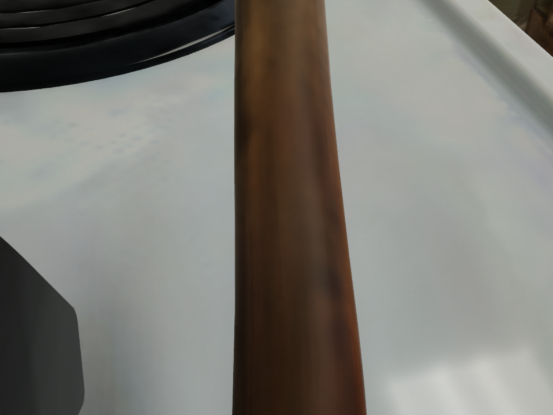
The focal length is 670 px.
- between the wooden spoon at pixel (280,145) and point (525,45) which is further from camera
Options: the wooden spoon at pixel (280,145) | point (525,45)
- point (525,45)
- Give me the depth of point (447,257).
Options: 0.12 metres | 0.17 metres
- 0.17 metres
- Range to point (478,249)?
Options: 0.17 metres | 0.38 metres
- 0.17 metres
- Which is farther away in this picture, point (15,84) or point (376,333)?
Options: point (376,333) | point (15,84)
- point (15,84)
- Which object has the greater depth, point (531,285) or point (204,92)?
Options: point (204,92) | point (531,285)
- point (204,92)
